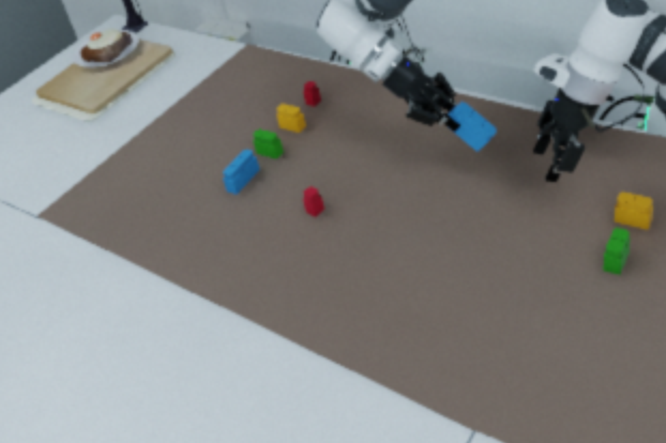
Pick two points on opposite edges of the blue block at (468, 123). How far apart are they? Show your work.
Physical span ≈ 9.3 cm
Endpoints: (454, 109), (488, 143)
Span in pixels = √((488 - 454)² + (143 - 109)²) = 48 px
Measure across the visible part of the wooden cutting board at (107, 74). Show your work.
Physical span ≈ 34.5 cm
Endpoints: (57, 111), (151, 42)
Span in pixels = √((151 - 57)² + (111 - 42)²) = 117 px
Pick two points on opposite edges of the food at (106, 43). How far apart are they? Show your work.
Physical span ≈ 12.6 cm
Endpoints: (89, 61), (119, 31)
Span in pixels = √((119 - 89)² + (61 - 31)²) = 42 px
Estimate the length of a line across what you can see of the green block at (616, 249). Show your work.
Physical span ≈ 8.1 cm
Endpoints: (611, 273), (622, 229)
Span in pixels = √((622 - 611)² + (273 - 229)²) = 45 px
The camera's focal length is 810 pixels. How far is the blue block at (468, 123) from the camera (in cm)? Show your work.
Distance from the camera = focal length × physical span / span in pixels = 810 × 9.3 / 48 = 156.9 cm
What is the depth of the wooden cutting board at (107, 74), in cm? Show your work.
Distance from the camera = focal length × physical span / span in pixels = 810 × 34.5 / 117 = 238.8 cm
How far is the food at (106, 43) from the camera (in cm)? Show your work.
Distance from the camera = focal length × physical span / span in pixels = 810 × 12.6 / 42 = 243.0 cm
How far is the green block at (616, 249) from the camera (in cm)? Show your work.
Distance from the camera = focal length × physical span / span in pixels = 810 × 8.1 / 45 = 145.8 cm
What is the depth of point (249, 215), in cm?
174.7
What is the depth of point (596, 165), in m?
1.659
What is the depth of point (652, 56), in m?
1.342
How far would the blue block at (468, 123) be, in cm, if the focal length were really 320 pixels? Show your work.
Distance from the camera = focal length × physical span / span in pixels = 320 × 9.3 / 48 = 62.0 cm
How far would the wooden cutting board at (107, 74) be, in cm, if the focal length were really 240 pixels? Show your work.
Distance from the camera = focal length × physical span / span in pixels = 240 × 34.5 / 117 = 70.8 cm
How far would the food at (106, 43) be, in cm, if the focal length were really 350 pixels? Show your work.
Distance from the camera = focal length × physical span / span in pixels = 350 × 12.6 / 42 = 105.0 cm
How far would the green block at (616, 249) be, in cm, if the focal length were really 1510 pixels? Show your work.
Distance from the camera = focal length × physical span / span in pixels = 1510 × 8.1 / 45 = 271.8 cm
